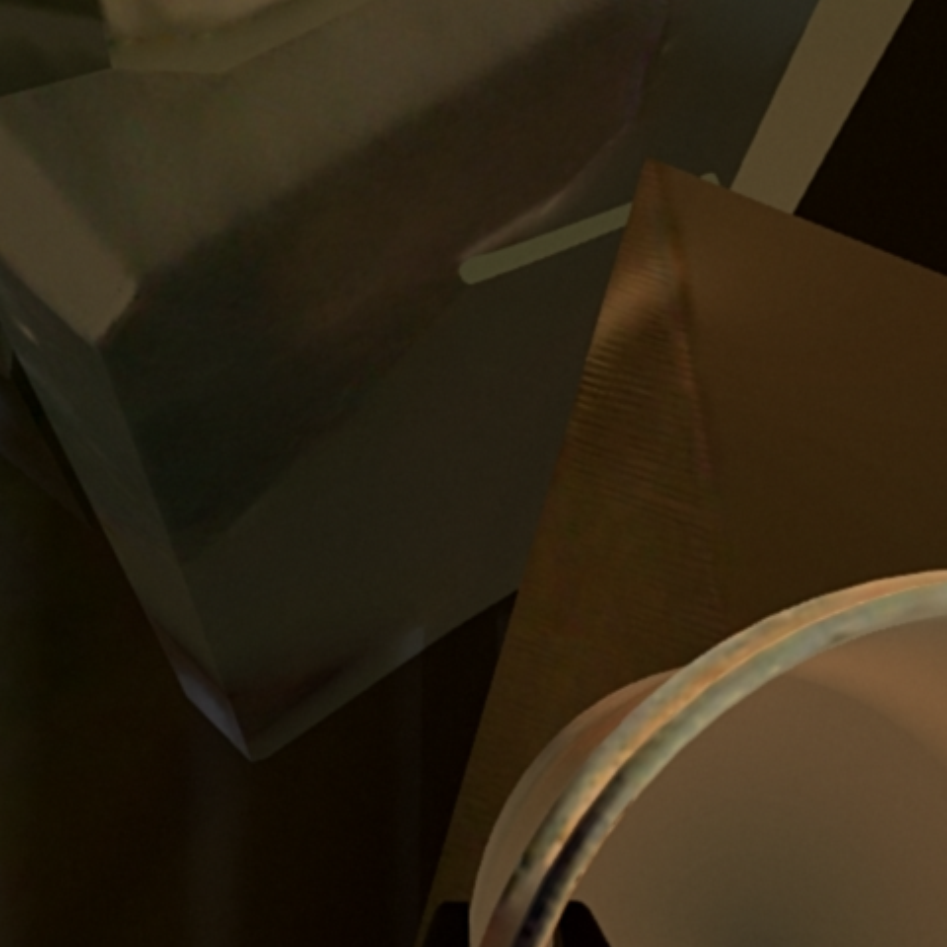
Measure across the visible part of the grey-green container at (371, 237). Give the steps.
Actual size ≈ 30.2 cm
Edge pixels: (67, 457), (769, 106)
Size in pixels = sqrt((769 - 67)^2 + (457 - 106)^2) = 785 px
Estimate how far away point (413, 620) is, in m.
0.779
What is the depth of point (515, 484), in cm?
66.8
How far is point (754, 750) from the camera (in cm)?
22.3
